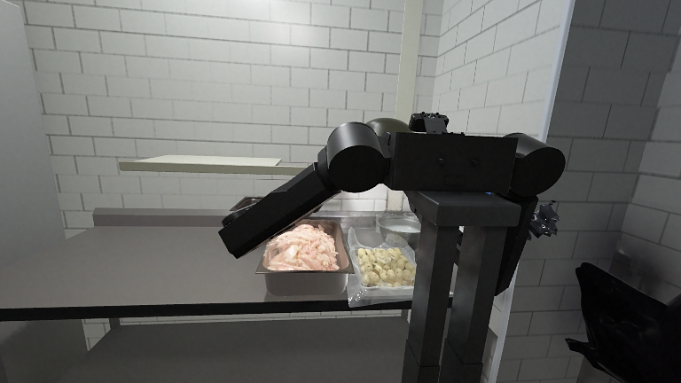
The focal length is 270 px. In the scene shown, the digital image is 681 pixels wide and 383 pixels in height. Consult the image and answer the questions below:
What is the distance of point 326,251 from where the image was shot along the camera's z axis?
110.0 centimetres

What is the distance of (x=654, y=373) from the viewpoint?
0.597 m

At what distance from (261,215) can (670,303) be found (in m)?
0.984

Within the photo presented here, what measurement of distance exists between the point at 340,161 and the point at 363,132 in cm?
8.3

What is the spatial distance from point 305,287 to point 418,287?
0.466m

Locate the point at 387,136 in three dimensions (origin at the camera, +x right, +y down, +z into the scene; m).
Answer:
(0.101, -0.116, 0.574)

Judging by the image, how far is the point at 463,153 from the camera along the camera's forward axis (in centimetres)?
54.8

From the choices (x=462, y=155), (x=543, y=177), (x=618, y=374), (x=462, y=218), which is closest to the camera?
(x=462, y=218)

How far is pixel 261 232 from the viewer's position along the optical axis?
646 millimetres

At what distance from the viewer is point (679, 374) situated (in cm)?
57.7

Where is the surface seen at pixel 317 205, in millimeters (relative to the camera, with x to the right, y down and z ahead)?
(-51, 31, 604)

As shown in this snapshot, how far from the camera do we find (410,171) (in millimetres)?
545

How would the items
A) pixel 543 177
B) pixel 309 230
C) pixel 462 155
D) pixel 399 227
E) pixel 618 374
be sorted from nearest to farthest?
pixel 462 155 → pixel 543 177 → pixel 618 374 → pixel 309 230 → pixel 399 227

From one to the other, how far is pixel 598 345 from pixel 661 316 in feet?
0.507

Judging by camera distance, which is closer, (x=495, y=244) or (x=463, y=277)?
(x=495, y=244)

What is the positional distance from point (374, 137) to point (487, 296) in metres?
0.385

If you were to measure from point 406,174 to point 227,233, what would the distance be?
462mm

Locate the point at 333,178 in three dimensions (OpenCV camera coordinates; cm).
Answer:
(-1.4, -2.7, 56.1)

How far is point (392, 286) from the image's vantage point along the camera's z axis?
97.2 cm

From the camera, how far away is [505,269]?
2.402 ft

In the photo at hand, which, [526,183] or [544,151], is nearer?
[544,151]

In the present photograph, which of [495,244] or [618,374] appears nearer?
[495,244]

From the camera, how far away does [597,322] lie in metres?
0.696
